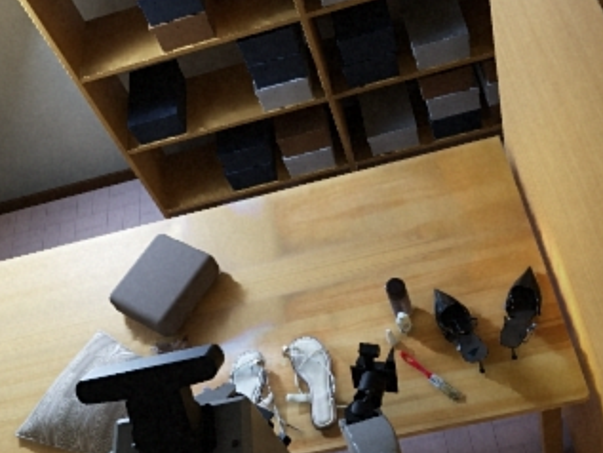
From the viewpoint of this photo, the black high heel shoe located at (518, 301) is 6.5ft away.
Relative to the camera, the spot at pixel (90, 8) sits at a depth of 9.7ft.
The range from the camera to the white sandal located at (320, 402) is 6.4ft.
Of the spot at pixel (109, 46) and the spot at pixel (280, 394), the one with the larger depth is the spot at pixel (109, 46).
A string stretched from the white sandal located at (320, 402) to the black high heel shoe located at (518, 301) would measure 1.8ft.
